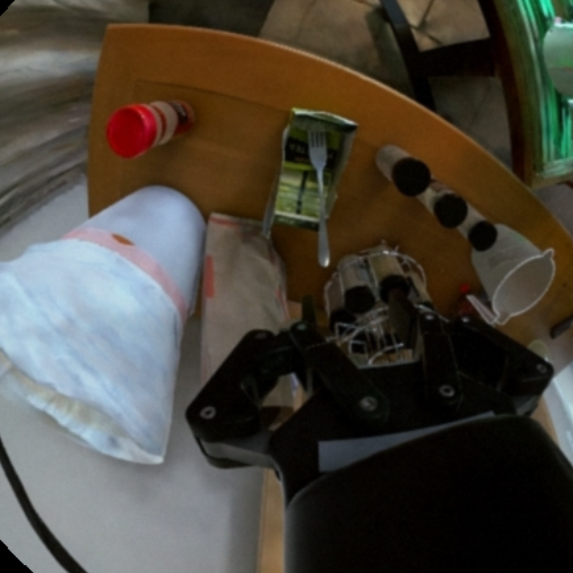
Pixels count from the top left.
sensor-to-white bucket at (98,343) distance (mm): 155
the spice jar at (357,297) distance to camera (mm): 353
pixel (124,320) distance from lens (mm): 189
